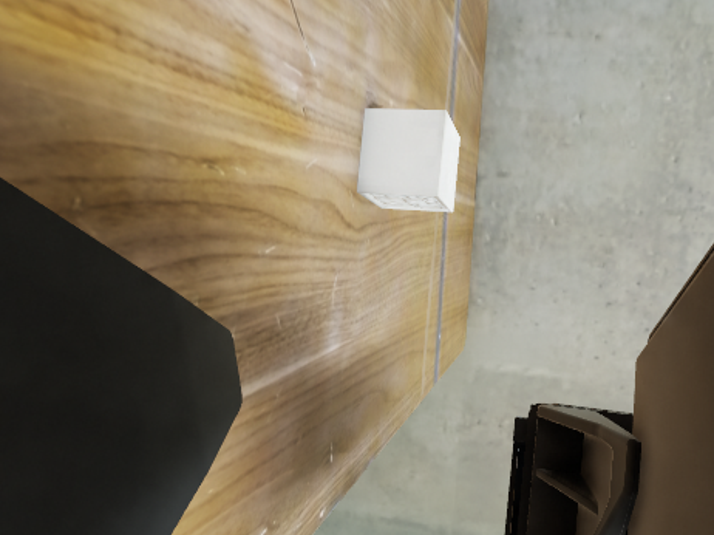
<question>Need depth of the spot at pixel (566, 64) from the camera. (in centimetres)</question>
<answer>About 79.8 centimetres</answer>
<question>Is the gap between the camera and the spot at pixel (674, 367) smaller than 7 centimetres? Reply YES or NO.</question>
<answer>NO</answer>
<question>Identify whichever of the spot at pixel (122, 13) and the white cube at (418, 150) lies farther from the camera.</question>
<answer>The white cube at (418, 150)</answer>
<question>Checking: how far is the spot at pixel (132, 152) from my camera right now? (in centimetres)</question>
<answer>About 18.7 centimetres</answer>
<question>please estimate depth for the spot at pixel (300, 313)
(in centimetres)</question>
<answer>About 30.6 centimetres</answer>
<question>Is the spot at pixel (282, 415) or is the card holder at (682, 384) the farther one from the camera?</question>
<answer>The spot at pixel (282, 415)</answer>
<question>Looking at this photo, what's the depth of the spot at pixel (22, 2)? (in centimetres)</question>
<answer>About 15.1 centimetres</answer>
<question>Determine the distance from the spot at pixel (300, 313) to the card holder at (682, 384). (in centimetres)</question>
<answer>About 22.8 centimetres</answer>
